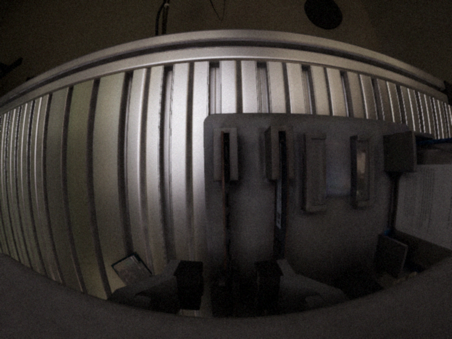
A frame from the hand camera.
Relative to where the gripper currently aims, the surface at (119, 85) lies 10 cm to the left and 13 cm up.
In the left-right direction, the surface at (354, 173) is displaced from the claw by 10 cm to the right.
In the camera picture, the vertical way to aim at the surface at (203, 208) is up.
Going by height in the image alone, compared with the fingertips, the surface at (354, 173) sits higher.
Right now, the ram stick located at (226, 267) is 3 cm from the gripper tips.
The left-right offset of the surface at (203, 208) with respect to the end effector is 2 cm to the left.
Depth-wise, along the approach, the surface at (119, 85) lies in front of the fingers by 7 cm.
